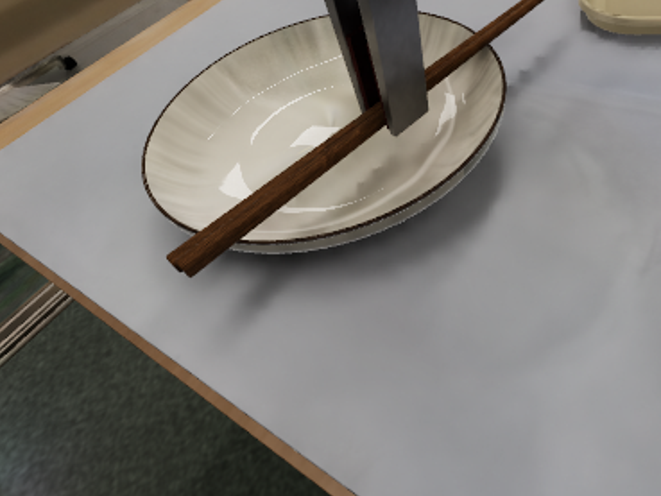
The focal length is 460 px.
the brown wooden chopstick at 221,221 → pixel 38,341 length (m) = 1.113
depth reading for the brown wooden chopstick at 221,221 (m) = 0.184
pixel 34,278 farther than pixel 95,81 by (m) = 0.809
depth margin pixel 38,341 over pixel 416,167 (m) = 0.897
